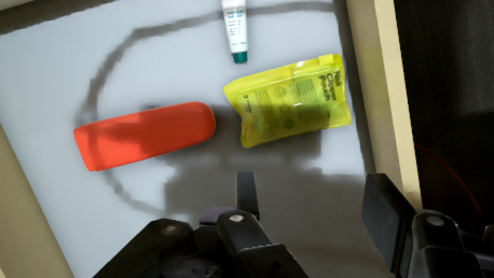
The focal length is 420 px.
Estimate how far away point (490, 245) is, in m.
0.118
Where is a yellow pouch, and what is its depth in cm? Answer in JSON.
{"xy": [278, 103], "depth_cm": 34.2}
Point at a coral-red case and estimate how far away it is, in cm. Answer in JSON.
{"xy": [110, 144], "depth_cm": 35.8}
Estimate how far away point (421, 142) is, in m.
0.951
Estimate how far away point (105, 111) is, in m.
0.369
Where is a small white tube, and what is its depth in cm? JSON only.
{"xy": [237, 43], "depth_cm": 33.3}
